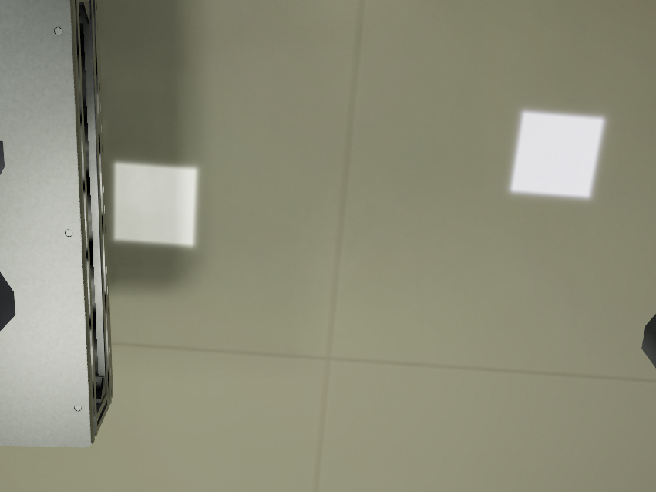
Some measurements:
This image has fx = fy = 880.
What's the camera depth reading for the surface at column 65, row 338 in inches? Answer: I'd say 44.5 inches.
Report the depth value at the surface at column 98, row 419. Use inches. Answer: I'd estimate 48.7 inches.
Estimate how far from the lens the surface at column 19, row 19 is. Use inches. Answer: The camera is 39.5 inches from the surface at column 19, row 19.
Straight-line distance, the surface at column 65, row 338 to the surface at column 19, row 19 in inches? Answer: About 15.6 inches.
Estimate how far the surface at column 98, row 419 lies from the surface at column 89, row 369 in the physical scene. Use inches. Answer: Approximately 4.7 inches.
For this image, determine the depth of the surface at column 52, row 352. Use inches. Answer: The camera is 44.7 inches from the surface at column 52, row 352.
